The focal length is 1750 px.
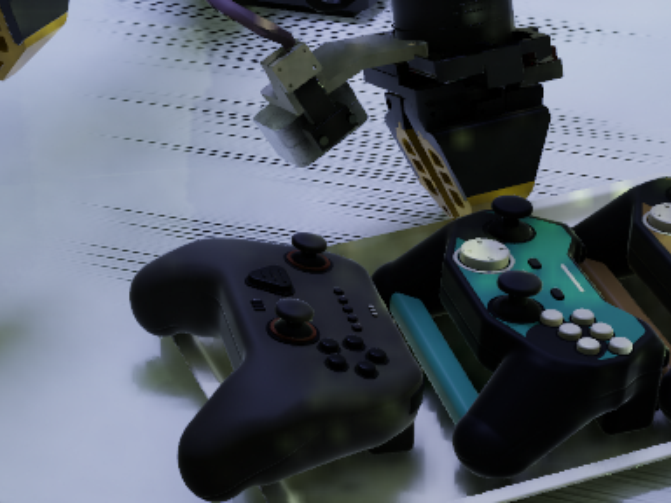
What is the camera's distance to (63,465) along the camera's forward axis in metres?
0.715

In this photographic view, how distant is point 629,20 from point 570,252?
1.296 feet

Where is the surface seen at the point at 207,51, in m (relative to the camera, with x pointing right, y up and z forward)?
(-0.081, 0.126, 1.100)

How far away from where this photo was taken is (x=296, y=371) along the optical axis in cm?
66.8

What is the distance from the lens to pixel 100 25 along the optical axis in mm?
1148

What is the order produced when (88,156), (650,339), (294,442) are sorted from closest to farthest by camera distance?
(294,442) → (650,339) → (88,156)

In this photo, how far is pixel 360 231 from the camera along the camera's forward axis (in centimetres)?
88.2

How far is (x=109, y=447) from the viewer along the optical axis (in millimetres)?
724

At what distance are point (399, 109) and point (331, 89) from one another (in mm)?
59

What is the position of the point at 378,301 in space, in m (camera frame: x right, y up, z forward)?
(0.018, -0.021, 0.735)

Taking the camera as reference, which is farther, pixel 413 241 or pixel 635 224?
pixel 413 241

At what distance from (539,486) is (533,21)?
51.3 cm

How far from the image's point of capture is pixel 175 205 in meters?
0.916

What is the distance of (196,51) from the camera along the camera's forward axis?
3.612 ft

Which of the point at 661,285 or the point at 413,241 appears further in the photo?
the point at 413,241

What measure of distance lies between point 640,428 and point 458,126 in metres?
0.177

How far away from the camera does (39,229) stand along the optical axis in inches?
35.35
